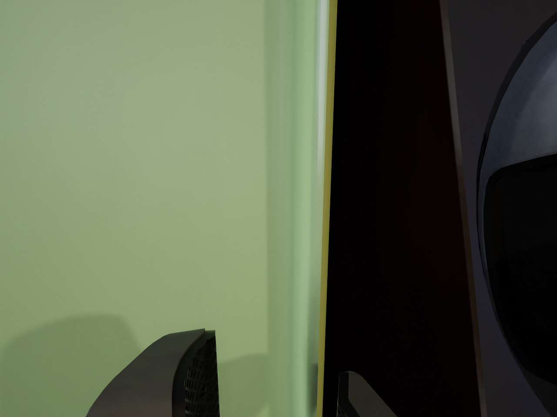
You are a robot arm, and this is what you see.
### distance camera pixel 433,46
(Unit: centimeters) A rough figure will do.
12 cm

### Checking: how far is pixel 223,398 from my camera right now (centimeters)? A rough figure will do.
18 cm

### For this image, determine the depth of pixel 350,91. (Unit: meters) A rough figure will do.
0.13 m

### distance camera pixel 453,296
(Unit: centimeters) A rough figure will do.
14 cm

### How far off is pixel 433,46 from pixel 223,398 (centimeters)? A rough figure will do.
14 cm

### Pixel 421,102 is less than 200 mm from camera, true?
yes

